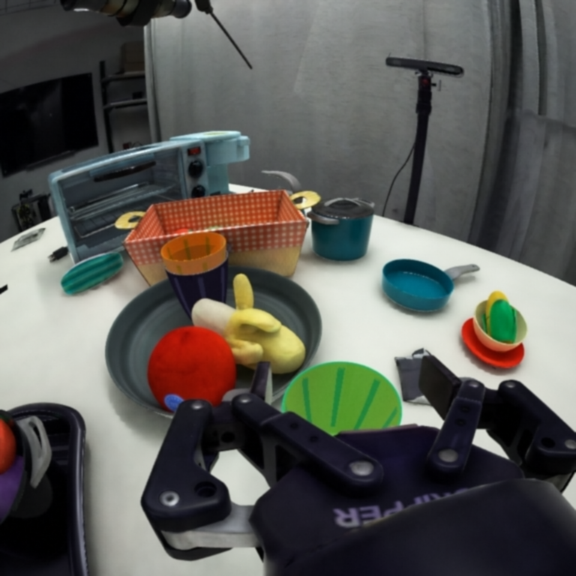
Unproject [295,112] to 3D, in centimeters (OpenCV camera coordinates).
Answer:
(3.2, -78.0, 114.5)

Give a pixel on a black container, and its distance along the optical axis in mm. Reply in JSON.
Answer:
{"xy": [48, 514], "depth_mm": 112}

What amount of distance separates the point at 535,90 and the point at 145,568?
135.3 centimetres

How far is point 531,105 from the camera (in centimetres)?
60.5

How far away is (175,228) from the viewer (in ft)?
1.730

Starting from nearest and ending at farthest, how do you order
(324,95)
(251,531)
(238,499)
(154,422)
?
1. (251,531)
2. (238,499)
3. (154,422)
4. (324,95)

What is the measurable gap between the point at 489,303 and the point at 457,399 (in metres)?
0.305

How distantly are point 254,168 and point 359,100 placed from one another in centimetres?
65.8

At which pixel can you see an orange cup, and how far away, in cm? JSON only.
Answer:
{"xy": [212, 244], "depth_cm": 36.0}

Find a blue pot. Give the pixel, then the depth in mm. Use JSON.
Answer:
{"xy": [358, 232], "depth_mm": 469}

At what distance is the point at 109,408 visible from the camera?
251mm

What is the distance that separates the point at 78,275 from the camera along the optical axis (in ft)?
1.362

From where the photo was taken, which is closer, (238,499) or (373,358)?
(238,499)

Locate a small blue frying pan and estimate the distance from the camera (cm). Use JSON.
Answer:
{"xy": [409, 290], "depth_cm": 42.2}

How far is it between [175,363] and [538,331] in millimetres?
486

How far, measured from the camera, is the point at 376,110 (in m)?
0.944

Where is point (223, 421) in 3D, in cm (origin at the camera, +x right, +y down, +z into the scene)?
(-2.5, 5.1, 10.2)

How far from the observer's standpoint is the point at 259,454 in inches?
4.10

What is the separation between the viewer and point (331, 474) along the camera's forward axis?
0.066 metres

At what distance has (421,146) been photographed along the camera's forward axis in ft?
1.836

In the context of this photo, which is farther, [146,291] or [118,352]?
[146,291]
